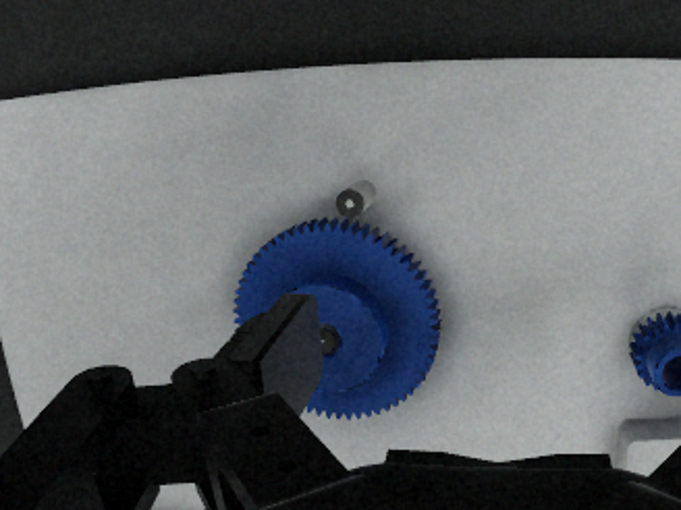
Question: What margin of depth does the large blue gear seen at 401,334 have over point 549,492, in inches? Answer in JSON.
Answer: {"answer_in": 4.5}

Question: Between point 439,305 and the large blue gear seen at 401,334, how far is it, in inches? Answer in JSON.
Answer: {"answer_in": 0.6}

Question: Let me know the depth of point 484,299. Measure in inches. Answer in JSON.
Answer: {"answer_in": 7.5}

Question: I'd like the distance from the camera to point 439,305. Measure in inches. Answer in JSON.
Answer: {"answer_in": 7.7}

Question: Give me the range from the camera to point 603,94. Measure in inches. Answer in JSON.
Answer: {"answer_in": 6.6}

Question: how far is point 391,233 from point 603,94 in real life
Measure in inches. Answer in JSON.
Answer: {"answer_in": 2.9}

